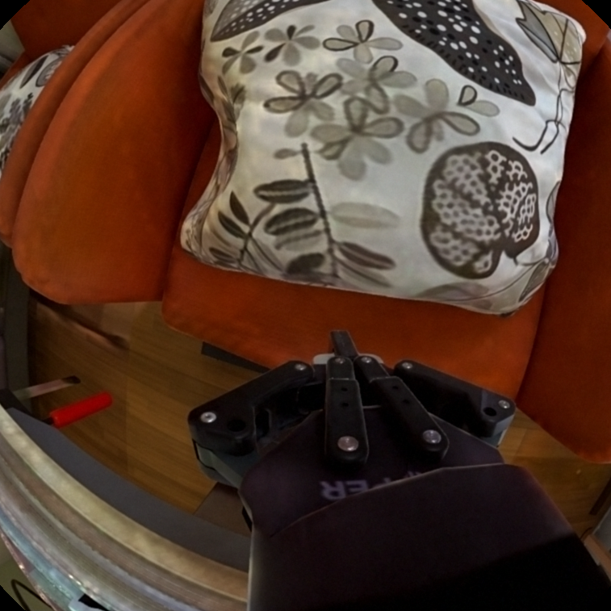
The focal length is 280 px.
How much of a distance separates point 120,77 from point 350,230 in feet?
0.976

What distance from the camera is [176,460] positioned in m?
0.935

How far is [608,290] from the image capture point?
0.607 feet

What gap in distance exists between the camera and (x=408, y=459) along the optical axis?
2.76 inches

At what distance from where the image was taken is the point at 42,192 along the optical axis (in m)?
0.172

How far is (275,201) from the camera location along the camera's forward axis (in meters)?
0.199

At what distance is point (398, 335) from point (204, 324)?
0.251 m

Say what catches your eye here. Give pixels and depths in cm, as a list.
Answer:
- cushion [420, 207]: 17.7 cm

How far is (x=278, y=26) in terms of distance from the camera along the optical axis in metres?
0.148

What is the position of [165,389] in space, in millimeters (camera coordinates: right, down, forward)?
(-510, 305, 922)

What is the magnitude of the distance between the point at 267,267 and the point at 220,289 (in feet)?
0.439

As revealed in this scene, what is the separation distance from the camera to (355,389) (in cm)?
9.6

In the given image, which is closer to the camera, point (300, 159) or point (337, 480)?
point (337, 480)

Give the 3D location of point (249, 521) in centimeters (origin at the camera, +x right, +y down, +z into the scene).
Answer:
(-1.6, 6.1, 6.3)

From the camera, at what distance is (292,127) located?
17.2 centimetres

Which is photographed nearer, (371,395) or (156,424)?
(371,395)

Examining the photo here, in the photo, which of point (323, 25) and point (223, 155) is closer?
point (323, 25)
